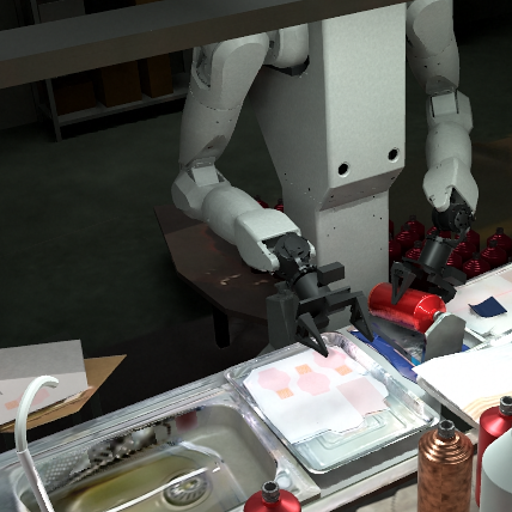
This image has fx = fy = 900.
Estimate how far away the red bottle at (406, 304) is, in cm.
189.0
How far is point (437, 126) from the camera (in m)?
2.11
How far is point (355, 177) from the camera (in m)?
1.81
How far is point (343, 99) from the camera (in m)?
1.72
